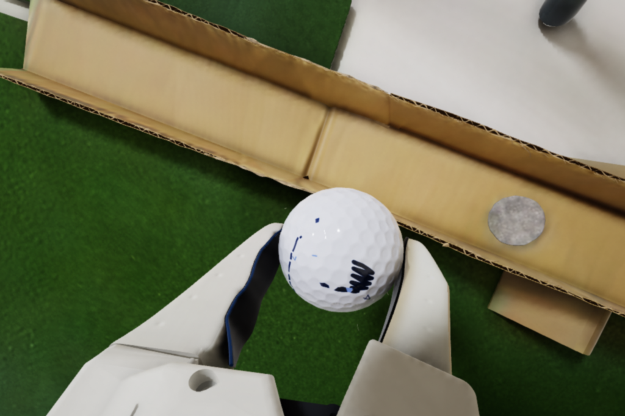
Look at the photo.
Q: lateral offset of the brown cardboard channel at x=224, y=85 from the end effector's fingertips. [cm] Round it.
7 centimeters to the left.
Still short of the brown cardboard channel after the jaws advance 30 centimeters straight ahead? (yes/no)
No.
